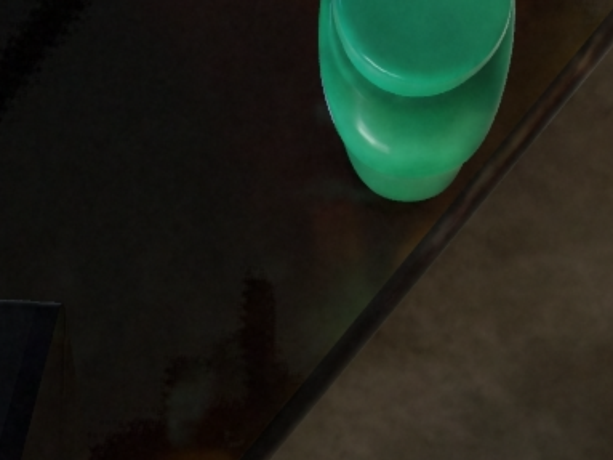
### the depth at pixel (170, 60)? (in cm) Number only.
27.3

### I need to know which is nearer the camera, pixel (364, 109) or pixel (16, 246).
pixel (364, 109)

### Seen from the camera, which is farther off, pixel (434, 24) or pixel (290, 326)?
pixel (290, 326)

